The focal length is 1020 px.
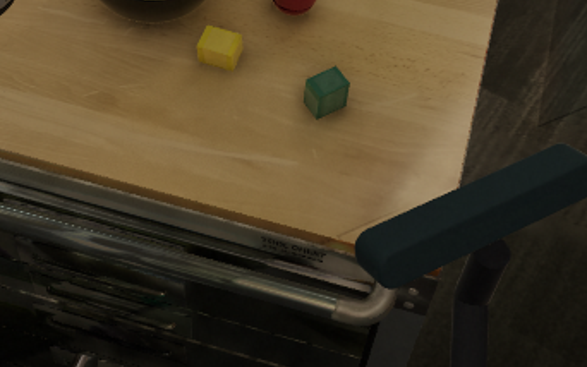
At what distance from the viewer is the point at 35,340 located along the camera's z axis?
139.1 cm

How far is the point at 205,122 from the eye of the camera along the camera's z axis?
1.05 metres

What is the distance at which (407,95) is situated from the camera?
108.4 centimetres

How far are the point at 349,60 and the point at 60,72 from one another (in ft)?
1.01

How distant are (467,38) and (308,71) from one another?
0.607ft

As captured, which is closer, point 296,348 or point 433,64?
point 433,64

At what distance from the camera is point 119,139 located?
1.03 m

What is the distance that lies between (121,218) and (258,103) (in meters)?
0.18

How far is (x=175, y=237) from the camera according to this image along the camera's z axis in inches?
41.14

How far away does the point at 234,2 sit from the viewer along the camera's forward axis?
1140 mm

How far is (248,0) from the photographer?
1.14 m

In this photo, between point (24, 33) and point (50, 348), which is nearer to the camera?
point (24, 33)

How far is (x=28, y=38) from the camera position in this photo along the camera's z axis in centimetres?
109.4

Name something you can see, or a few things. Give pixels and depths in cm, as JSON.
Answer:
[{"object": "yellow block", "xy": [220, 48], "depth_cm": 106.0}]

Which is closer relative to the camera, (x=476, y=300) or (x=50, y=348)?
(x=476, y=300)

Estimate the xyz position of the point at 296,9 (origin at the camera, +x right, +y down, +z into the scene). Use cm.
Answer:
(0.3, -19.0, 111.1)

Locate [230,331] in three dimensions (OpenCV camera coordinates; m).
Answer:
(-0.073, 0.172, 1.194)

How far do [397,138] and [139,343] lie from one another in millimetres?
453
